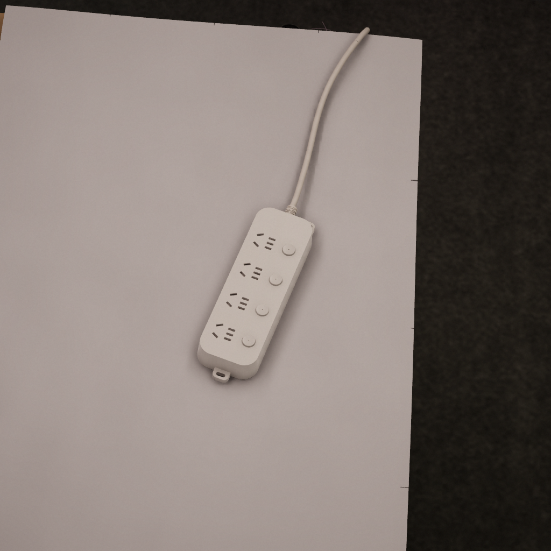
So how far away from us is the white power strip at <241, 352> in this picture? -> 239 cm
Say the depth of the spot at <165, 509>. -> 232 cm
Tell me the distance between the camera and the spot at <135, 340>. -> 242 cm
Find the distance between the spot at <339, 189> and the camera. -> 254 cm
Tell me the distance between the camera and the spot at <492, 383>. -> 316 cm
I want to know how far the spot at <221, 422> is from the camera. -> 238 cm
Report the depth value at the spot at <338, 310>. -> 246 cm
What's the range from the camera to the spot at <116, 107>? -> 258 cm
